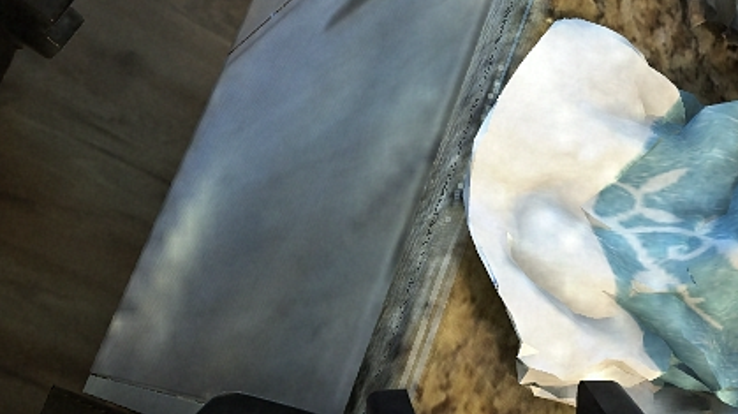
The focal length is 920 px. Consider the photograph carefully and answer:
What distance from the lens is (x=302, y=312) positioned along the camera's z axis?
523 mm

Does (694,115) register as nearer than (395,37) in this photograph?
Yes

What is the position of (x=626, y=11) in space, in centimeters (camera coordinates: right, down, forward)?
(10.4, -7.9, 38.5)

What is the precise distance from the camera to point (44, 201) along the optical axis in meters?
1.100

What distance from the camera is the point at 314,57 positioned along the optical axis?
2.472 ft

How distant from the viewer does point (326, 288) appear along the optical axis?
50.7cm

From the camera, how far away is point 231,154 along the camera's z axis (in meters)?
0.862

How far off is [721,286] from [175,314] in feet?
1.758

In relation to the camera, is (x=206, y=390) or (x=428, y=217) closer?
(x=428, y=217)

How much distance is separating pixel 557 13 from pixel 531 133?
0.194 feet

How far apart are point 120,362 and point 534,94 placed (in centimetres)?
65.1

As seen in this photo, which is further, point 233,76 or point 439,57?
point 233,76

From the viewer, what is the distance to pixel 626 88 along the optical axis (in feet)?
1.169

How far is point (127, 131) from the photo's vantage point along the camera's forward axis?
115.7 cm

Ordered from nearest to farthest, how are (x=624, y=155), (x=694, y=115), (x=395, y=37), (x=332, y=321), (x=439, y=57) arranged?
(x=624, y=155) → (x=694, y=115) → (x=332, y=321) → (x=439, y=57) → (x=395, y=37)

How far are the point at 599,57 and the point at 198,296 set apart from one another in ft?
1.519

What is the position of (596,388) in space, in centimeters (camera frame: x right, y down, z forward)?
(3.9, 3.1, 16.1)

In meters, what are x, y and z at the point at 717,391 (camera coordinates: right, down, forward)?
(0.125, 0.066, 0.337)

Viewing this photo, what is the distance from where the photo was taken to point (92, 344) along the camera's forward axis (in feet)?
3.624

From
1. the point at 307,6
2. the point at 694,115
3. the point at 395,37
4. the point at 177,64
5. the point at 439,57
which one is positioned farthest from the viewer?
the point at 177,64

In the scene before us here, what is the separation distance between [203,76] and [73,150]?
0.652ft

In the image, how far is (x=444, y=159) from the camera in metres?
0.365

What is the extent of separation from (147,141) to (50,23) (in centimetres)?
81.1
